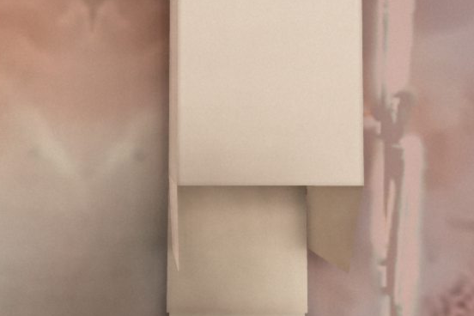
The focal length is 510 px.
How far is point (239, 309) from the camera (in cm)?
14.5
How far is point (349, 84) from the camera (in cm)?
11.0
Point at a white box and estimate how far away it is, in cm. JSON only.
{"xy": [233, 264], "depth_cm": 14.6}
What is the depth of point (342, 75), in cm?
11.0
